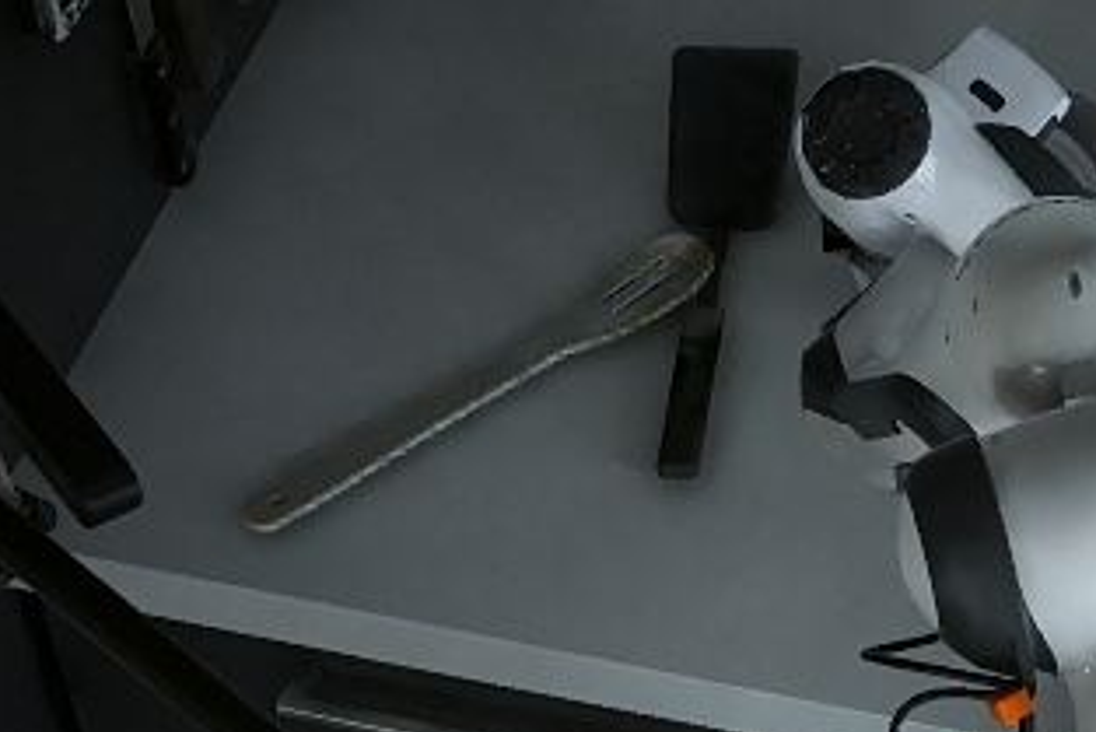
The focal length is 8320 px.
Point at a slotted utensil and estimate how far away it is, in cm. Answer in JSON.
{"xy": [646, 271], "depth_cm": 469.5}
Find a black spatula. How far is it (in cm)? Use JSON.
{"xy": [744, 134], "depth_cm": 471.8}
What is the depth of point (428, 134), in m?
4.794
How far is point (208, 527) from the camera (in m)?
4.619
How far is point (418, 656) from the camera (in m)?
4.582
